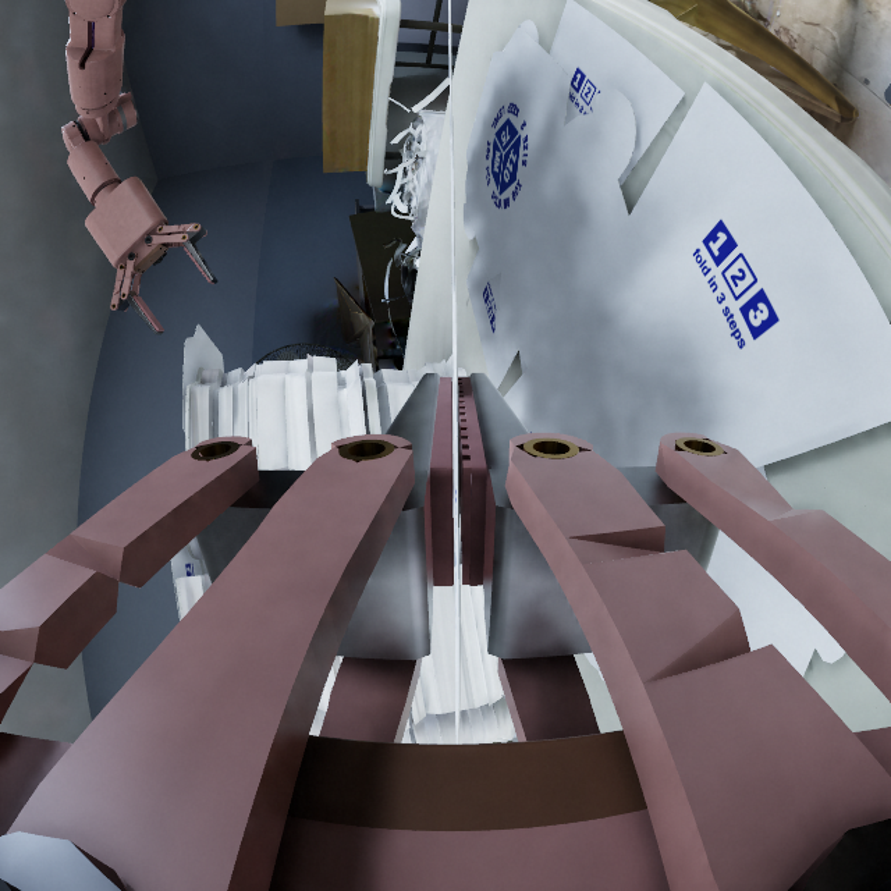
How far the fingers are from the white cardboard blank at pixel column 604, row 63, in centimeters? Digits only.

17.8

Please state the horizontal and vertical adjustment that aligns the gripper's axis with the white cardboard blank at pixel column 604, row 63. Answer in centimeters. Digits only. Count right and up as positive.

[6.8, 14.3]

